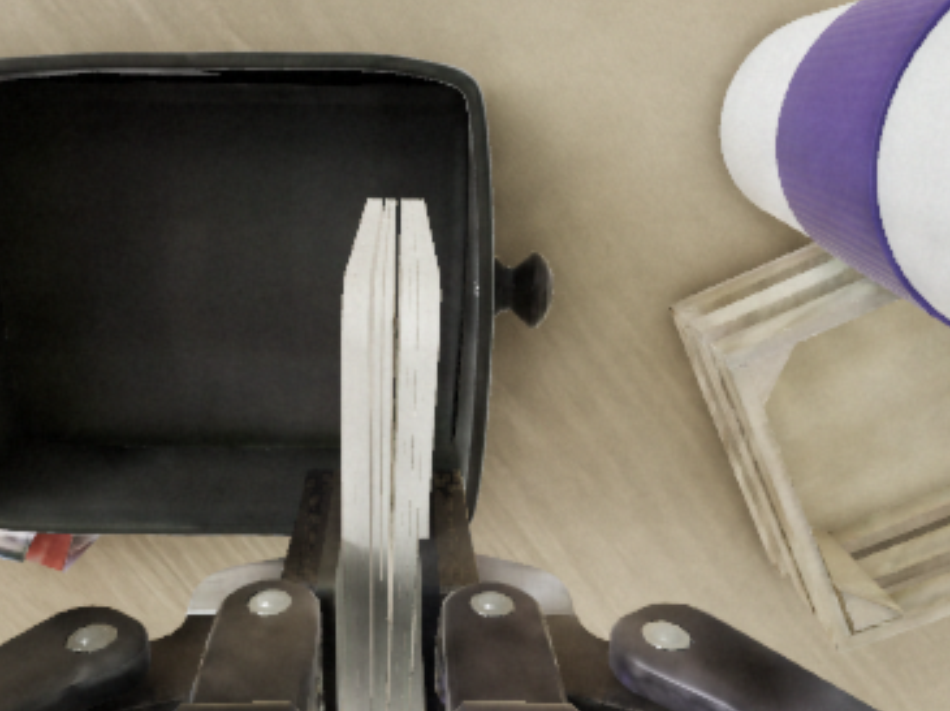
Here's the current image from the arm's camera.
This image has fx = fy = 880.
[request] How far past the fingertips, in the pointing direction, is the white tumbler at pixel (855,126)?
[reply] 6.0 cm.
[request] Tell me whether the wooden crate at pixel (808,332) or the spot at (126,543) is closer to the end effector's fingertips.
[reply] The wooden crate at pixel (808,332).
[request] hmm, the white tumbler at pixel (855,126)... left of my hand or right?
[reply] Right.
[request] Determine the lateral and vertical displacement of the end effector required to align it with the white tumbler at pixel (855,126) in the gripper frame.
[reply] Right: 10.0 cm, up: 6.3 cm.
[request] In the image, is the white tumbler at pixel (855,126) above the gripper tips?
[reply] Yes.
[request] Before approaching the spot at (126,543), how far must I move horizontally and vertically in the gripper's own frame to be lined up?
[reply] Left: 10.3 cm, down: 9.8 cm.
